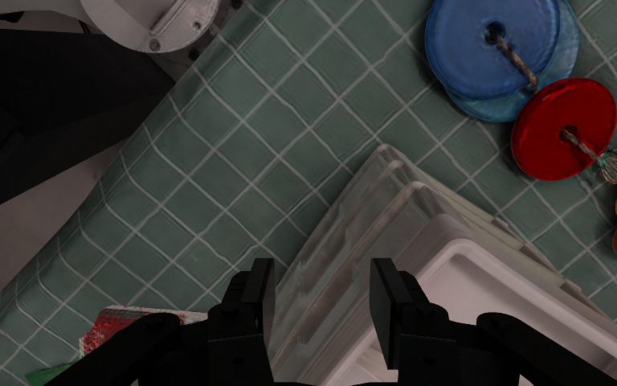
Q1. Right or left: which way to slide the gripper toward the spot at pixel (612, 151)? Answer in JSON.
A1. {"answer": "right"}

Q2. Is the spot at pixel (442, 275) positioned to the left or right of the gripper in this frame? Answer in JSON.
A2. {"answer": "right"}

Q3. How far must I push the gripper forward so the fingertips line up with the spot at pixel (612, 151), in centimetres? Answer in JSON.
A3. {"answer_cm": 26.7}

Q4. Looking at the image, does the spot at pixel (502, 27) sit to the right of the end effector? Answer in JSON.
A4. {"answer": true}

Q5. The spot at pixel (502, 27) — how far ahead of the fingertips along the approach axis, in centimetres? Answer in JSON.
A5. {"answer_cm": 24.0}

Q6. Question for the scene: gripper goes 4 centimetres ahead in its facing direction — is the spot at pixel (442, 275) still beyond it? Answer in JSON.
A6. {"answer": true}

